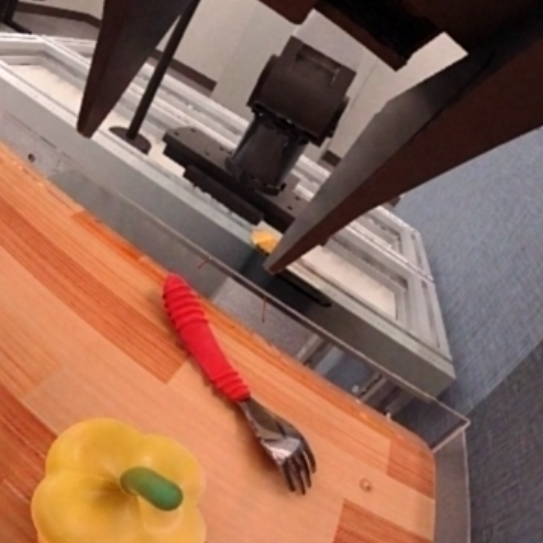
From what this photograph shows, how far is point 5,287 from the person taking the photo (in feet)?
0.597

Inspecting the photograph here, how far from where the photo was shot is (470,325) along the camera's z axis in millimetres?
461

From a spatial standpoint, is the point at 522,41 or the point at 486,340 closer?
the point at 522,41

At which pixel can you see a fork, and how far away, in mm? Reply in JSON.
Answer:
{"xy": [216, 363], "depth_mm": 221}

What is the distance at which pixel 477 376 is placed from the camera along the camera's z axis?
15.20 inches

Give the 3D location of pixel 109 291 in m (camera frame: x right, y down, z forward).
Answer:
(-0.089, 0.013, 0.226)

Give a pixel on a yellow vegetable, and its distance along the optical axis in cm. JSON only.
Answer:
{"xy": [109, 505], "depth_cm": 8.9}

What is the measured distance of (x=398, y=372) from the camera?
1.276ft

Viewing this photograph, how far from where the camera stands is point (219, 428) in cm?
19.7

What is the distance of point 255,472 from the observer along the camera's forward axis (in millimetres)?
187

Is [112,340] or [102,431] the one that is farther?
[112,340]

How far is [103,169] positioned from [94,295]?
0.668ft

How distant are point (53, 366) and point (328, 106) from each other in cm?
29.2

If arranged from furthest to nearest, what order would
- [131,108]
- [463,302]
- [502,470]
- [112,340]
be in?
1. [131,108]
2. [463,302]
3. [502,470]
4. [112,340]

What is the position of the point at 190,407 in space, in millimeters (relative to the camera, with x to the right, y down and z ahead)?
(-37, 67, 198)

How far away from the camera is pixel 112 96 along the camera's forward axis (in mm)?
121

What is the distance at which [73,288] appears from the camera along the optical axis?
21.1 centimetres

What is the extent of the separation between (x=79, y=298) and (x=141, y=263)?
0.196ft

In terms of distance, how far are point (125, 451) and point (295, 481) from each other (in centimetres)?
11.9
